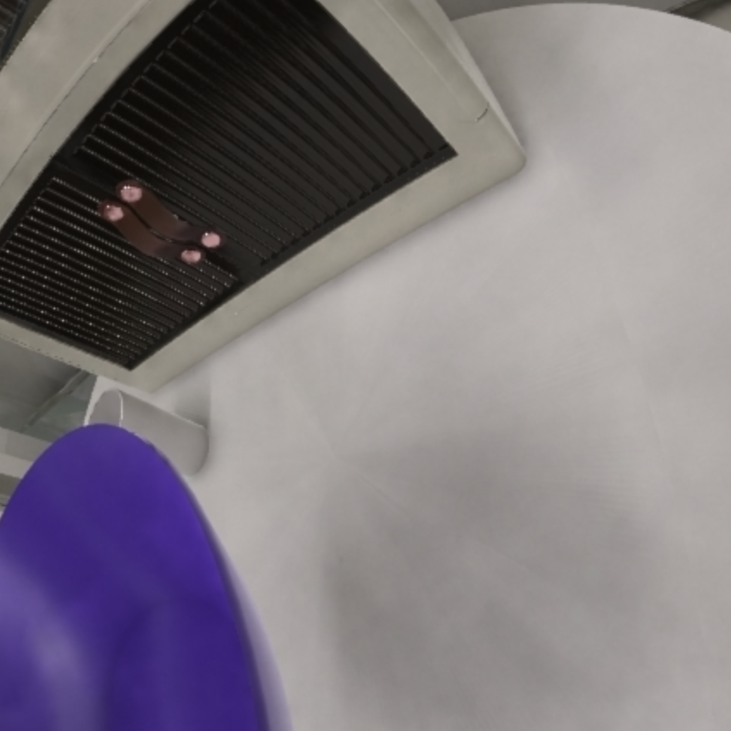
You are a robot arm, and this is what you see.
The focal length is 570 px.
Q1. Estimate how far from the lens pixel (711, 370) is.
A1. 0.278 m.

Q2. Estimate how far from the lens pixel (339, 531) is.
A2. 0.394 m.

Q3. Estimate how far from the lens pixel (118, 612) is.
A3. 0.190 m.

